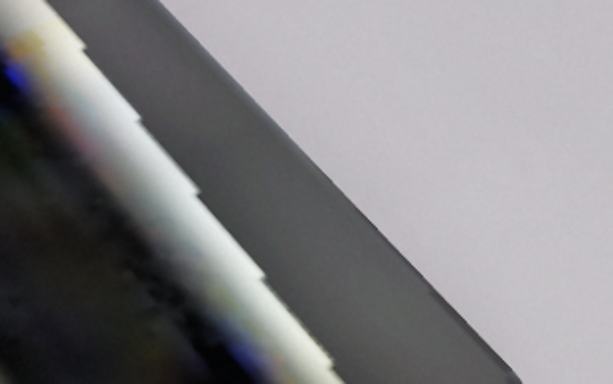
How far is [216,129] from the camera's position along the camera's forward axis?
205 millimetres

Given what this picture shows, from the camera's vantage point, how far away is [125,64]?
0.213 metres

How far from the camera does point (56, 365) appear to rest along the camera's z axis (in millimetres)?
179

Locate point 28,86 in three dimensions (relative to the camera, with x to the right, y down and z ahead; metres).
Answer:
(-0.036, -0.014, 0.209)

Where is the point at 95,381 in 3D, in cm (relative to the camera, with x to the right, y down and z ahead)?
(-2.3, 2.1, 17.8)

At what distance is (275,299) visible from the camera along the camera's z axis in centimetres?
18.7

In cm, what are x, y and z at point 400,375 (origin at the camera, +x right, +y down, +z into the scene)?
(1.0, 2.0, 18.0)

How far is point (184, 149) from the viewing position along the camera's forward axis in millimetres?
203

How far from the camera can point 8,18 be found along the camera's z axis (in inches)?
8.58

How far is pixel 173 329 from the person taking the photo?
18.3 cm

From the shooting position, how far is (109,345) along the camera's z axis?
181mm

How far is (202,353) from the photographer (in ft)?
0.595
